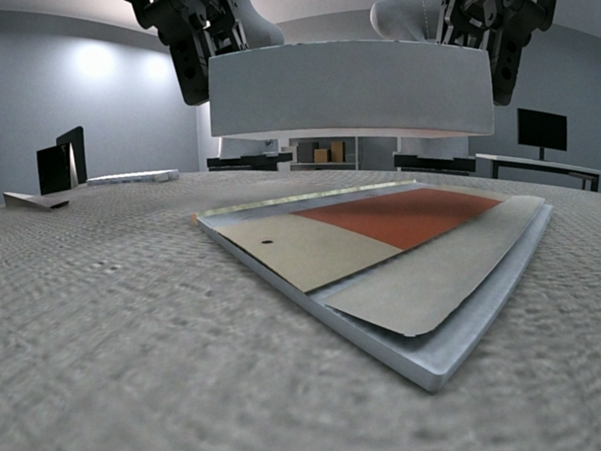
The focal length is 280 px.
What depth would a depth sensor at the camera report for the white box @ (359, 88)?
[1] 106 mm [2] 59 mm [3] 18 mm [4] 33 mm
Answer: 1
What depth would a depth sensor at the camera report for the beige orange card @ (316, 233)?
[1] 425 mm [2] 206 mm [3] 100 mm [4] 48 mm
Answer: 3
What depth would a depth sensor at the camera report for the long white slab @ (140, 177)?
[1] 682 mm [2] 431 mm
Answer: 2
What depth would a depth sensor at the camera report for point (219, 5)?
[1] 250 mm [2] 143 mm
Answer: 2
What depth would a depth sensor at the camera report for point (318, 219)?
[1] 119 mm [2] 260 mm
Answer: 1
